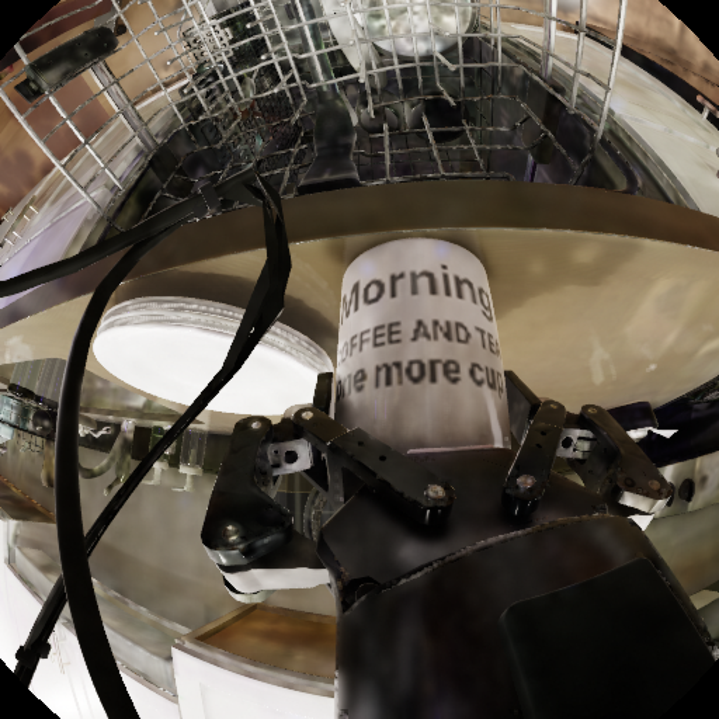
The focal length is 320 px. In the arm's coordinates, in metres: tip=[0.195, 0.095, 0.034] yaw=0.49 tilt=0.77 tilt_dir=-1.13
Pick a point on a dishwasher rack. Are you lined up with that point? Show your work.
Dishwasher rack: pixel (339, 135)
Spot straight below the gripper: (411, 299)
Offset right in the picture ≈ -0.062 m
Offset up in the picture ≈ -0.026 m (measured parallel to the ground, though from here the point appears above the landing spot)
Picture right, in the arm's axes = (cos(yaw), sin(yaw)) = (cos(0.49), sin(0.49)) = (0.882, 0.471)
Picture up, in the arm's axes = (-sin(yaw), cos(yaw)) = (-0.471, 0.882)
Move = offset right × picture right + offset up × picture up = -0.062 × (0.882, 0.471) + (-0.026) × (-0.471, 0.882) = (-0.042, -0.052) m
New position = tip + move = (0.195, 0.095) + (-0.042, -0.052) = (0.153, 0.043) m
Distance to move = √((-0.042)² + (-0.052)²) = 0.067 m
Lined up (within 0.02 m)? 0.067 ≥ 0.02, so no
